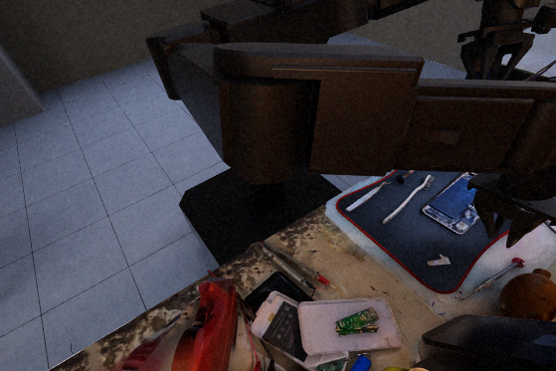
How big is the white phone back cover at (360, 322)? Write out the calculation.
Actual span ≈ 13.7 cm
Endpoints: (300, 328), (395, 320)
Span in the image = √((395 − 300)² + (328 − 320)²) = 95 px
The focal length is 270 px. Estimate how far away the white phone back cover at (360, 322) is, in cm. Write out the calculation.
Distance from the camera = focal length × actual span ÷ span in the image = 270 × 13.7 ÷ 95 = 38.9 cm
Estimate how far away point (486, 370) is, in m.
0.268
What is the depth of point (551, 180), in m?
0.288
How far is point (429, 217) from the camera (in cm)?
48.1
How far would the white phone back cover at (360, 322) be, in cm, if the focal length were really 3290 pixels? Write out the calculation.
Distance from the camera = focal length × actual span ÷ span in the image = 3290 × 13.7 ÷ 95 = 474.5 cm
